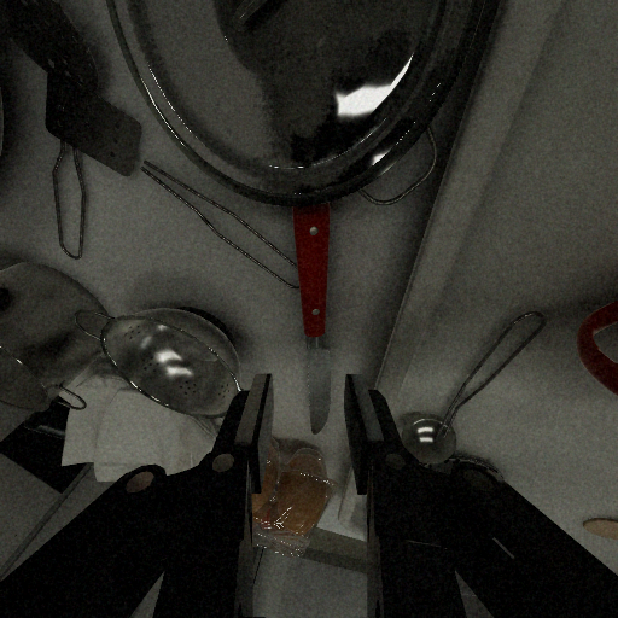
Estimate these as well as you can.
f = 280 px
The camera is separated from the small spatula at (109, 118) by 134 mm.
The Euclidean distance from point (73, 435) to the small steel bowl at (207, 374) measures 183 mm.
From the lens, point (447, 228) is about 106 mm away.
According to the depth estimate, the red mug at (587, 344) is 108 mm from the camera.
